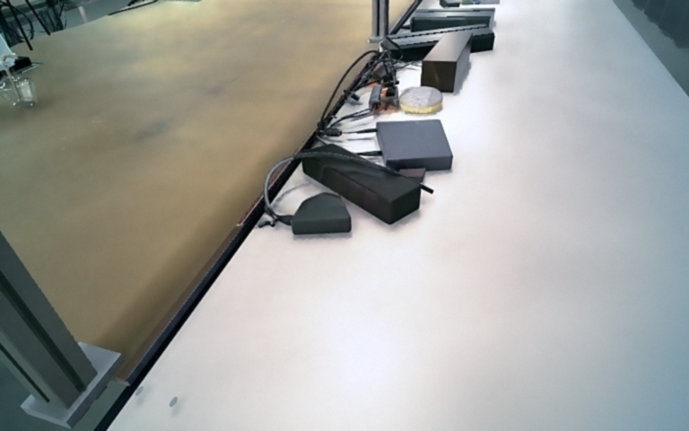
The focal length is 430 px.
**Question:** To grasp the black adapter at [319, 212], what opening width is needed?
**Answer:** 0.079 metres.

**Question:** The sponge at [414, 103] and the clear glass alcohol lamp at [25, 98]: distance?
**Answer:** 0.882 metres.

**Question:** I'm trying to figure out if the sponge at [414, 103] or the black adapter at [319, 212] is closer to the camera. Which?
**Answer:** The black adapter.

